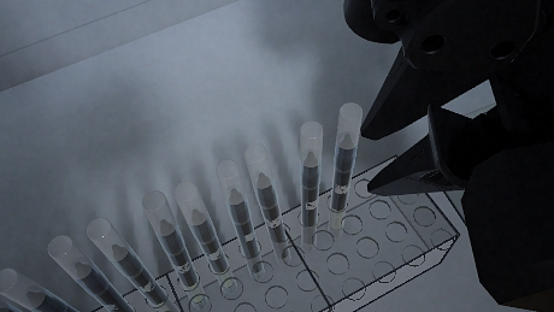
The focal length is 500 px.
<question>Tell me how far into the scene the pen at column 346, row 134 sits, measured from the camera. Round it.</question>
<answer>22 centimeters.</answer>
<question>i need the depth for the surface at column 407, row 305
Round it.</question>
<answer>30 centimeters.</answer>
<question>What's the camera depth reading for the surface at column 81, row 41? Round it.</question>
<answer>41 centimeters.</answer>
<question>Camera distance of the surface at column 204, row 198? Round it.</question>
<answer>35 centimeters.</answer>
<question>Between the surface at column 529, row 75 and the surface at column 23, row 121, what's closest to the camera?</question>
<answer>The surface at column 529, row 75.</answer>
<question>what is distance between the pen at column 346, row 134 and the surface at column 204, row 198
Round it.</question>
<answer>15 centimeters.</answer>
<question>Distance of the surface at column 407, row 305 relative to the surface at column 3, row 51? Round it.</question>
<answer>35 centimeters.</answer>
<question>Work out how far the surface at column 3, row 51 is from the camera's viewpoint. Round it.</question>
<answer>38 centimeters.</answer>
